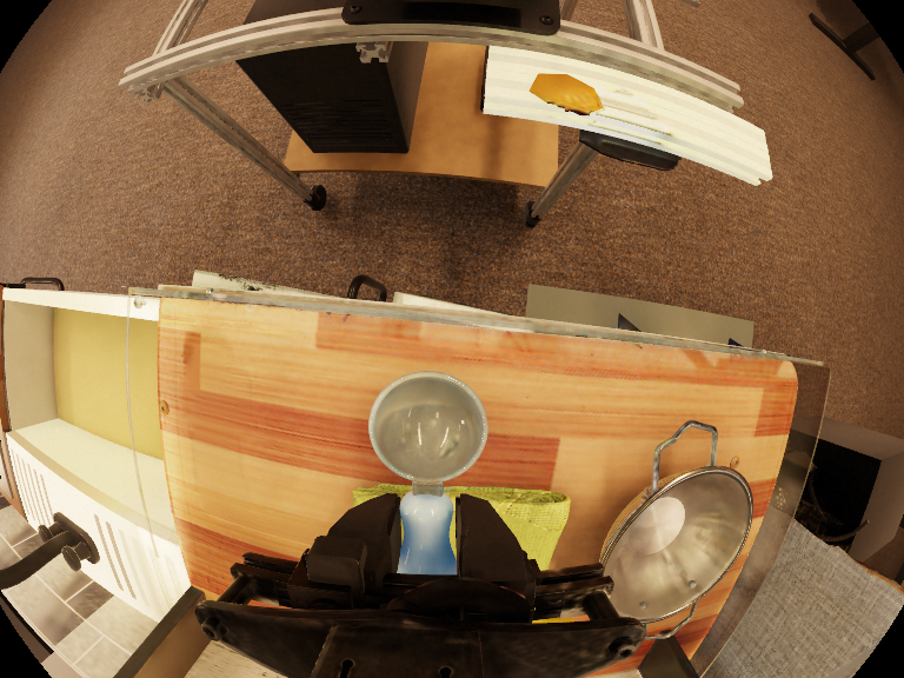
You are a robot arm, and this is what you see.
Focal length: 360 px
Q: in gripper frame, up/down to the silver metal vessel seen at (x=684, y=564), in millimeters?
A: It's 67 mm down.
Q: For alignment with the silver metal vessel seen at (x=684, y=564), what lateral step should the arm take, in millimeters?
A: That's 145 mm to the right.
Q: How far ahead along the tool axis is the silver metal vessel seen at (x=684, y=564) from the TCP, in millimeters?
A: Around 37 mm forward.
